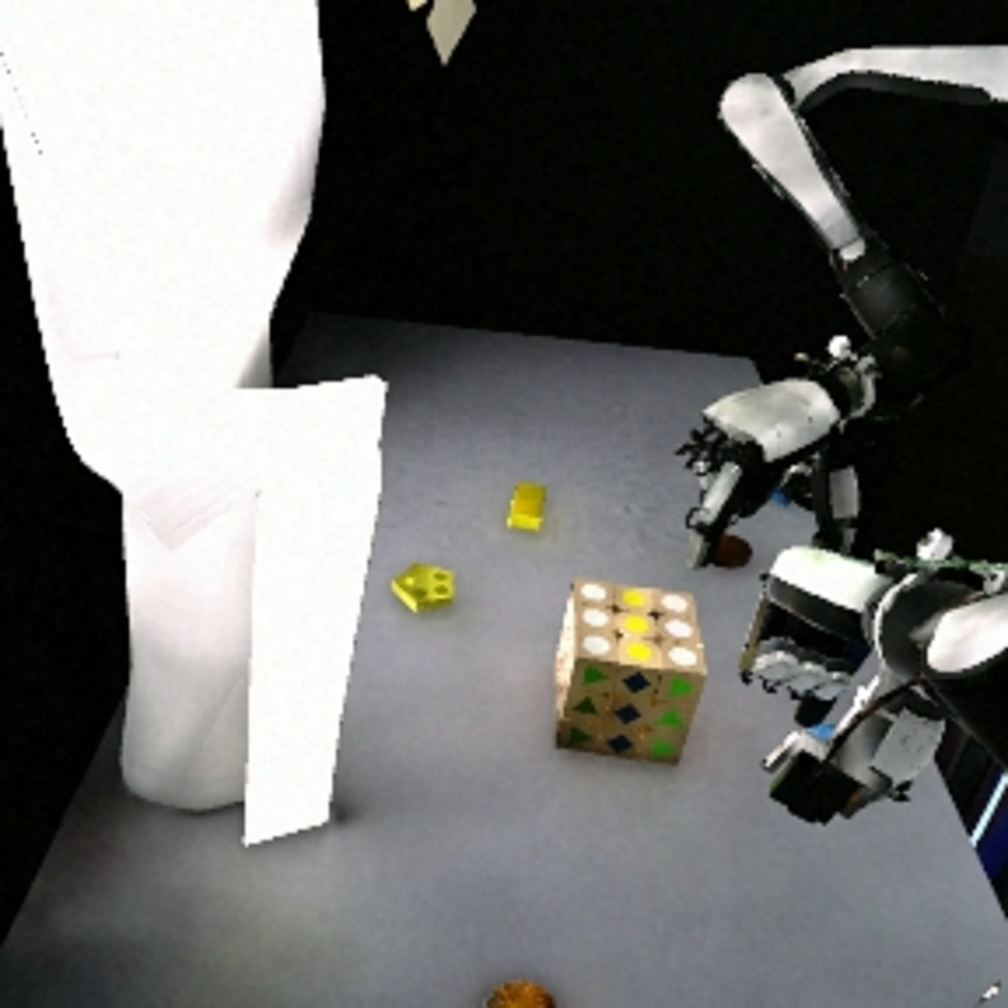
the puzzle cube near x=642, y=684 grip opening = 4.2 inches
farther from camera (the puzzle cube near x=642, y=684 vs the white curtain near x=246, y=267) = the white curtain
